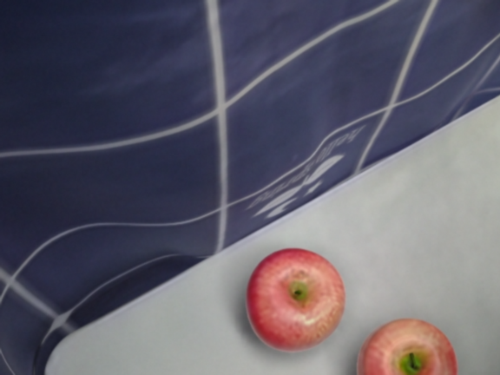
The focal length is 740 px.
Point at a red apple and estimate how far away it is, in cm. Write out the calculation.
Position in the image: (283, 310)
Edge pixels: (296, 248), (296, 352)
Span in pixels = 352 - 248 = 104 px
Actual span ≈ 8.0 cm
Depth = focal length * actual span / span in pixels = 740 * 8.0 / 104 = 56.9 cm
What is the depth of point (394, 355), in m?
0.549
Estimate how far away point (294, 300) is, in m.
0.564
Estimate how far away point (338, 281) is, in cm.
57.6
